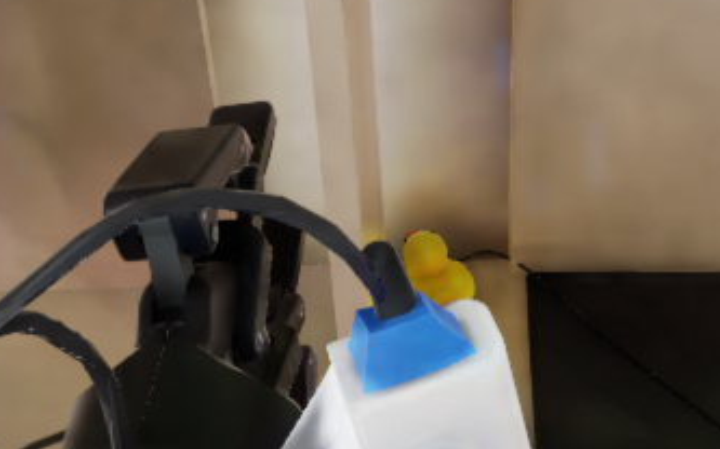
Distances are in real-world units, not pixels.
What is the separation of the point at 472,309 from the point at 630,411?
68.2 cm

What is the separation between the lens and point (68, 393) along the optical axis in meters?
1.042

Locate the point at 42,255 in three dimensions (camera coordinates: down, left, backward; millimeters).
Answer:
(23, 227, -1086)

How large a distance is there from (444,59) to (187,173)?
616 millimetres

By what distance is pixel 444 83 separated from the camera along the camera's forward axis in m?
1.036

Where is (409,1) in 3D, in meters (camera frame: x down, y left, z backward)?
(-0.145, -0.032, -0.987)

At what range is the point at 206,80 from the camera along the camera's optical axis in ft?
3.188

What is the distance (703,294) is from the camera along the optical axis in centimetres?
107.1

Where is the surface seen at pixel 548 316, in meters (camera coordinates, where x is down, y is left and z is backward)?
(0.063, -0.129, -1.065)

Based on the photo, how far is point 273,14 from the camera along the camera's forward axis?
994 millimetres

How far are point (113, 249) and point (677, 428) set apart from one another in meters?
0.403

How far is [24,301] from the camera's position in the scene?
0.311m

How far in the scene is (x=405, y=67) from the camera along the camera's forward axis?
1026 mm

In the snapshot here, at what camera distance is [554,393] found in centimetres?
101.6

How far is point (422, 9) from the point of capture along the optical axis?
0.992 metres
